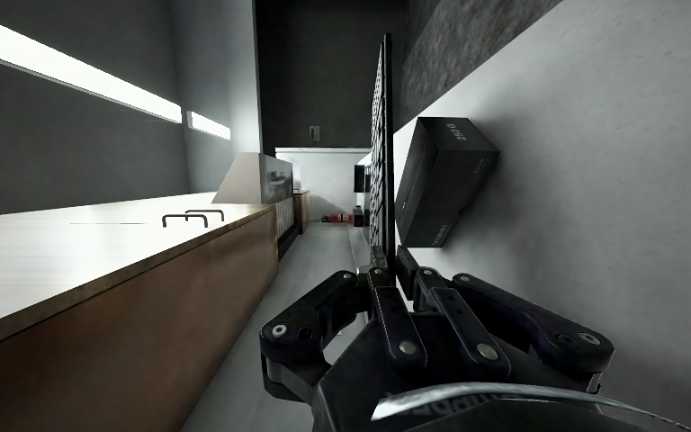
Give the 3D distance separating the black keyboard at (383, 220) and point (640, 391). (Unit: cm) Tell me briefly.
Best guess: 19.6 cm.
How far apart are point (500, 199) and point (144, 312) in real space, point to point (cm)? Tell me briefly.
Around 53.1 cm.
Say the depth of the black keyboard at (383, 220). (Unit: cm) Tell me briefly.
Around 17.9 cm.
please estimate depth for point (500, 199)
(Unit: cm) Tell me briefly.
I'd estimate 25.9 cm.
